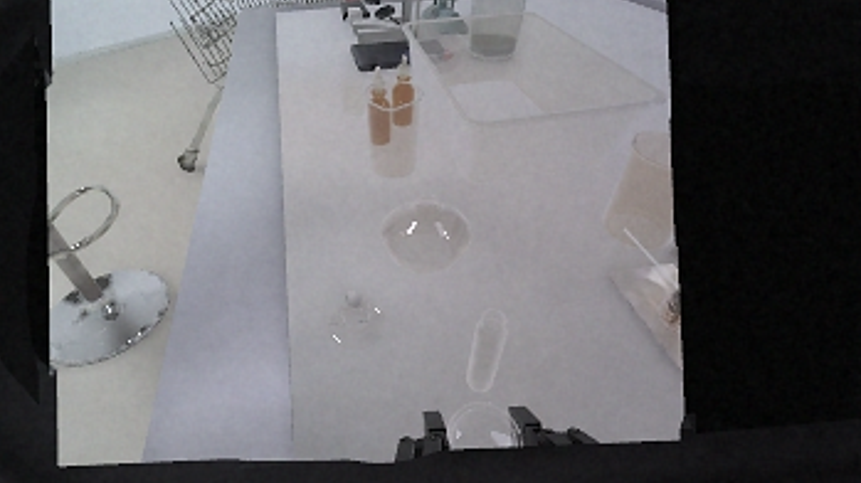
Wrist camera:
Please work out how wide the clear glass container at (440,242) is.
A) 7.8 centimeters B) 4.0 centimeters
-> A)
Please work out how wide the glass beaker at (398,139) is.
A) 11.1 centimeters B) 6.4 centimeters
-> B)
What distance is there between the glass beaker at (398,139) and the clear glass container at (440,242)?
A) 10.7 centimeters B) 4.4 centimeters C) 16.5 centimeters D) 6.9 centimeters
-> C)
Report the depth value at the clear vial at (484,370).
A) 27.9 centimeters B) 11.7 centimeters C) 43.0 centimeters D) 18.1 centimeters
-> A)
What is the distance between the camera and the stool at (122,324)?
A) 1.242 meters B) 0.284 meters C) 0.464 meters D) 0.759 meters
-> A)
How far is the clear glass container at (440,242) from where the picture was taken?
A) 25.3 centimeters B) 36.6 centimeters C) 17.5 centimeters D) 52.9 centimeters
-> B)
